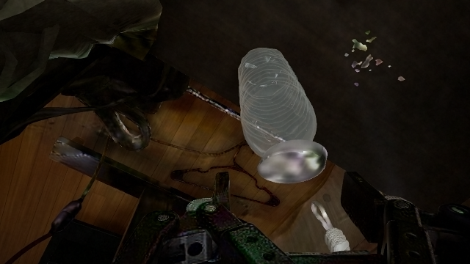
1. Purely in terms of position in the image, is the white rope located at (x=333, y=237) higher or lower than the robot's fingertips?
In the image, the white rope located at (x=333, y=237) appears lower than the robot's fingertips.
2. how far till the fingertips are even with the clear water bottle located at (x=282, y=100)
5 centimetres more.
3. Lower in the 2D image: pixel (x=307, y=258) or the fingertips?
In the 2D image, pixel (x=307, y=258) appears lower than the fingertips.
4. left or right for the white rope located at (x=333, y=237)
That's right.
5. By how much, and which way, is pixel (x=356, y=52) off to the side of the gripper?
Around 12 centimetres to the right.
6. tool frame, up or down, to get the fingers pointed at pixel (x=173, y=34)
You'd move up.
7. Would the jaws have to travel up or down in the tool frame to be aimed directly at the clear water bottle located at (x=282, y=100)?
Move the gripper up.
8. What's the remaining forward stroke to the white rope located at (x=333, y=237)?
5 centimetres from the fingertips.
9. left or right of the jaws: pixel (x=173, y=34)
My answer: left.
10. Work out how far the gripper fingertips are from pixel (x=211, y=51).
That's about 22 centimetres.
